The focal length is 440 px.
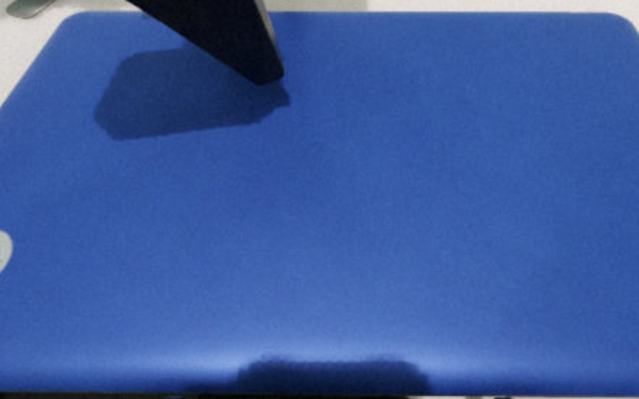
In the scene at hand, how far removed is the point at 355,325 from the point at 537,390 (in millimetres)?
47

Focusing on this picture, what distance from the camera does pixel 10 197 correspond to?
0.475 ft

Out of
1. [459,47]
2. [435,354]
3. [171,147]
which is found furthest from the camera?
[459,47]

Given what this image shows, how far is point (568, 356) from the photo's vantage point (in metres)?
0.105

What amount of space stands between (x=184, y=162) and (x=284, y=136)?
0.035 meters

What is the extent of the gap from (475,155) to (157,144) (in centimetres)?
10.9

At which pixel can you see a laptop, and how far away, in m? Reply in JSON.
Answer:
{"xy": [120, 160], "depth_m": 0.151}

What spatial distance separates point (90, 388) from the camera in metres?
0.112

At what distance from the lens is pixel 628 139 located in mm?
145

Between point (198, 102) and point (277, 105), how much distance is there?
0.098 feet

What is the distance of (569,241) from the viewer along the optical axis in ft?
0.404

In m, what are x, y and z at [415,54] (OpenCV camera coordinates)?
(0.040, -0.060, 0.178)

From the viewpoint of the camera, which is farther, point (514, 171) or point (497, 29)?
point (497, 29)

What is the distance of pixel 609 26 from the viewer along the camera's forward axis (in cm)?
18.4

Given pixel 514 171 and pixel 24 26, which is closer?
pixel 514 171

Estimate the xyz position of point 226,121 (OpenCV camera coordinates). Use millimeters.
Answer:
(-33, -28, 160)

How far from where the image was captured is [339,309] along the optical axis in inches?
4.57

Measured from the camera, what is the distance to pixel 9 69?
223 millimetres
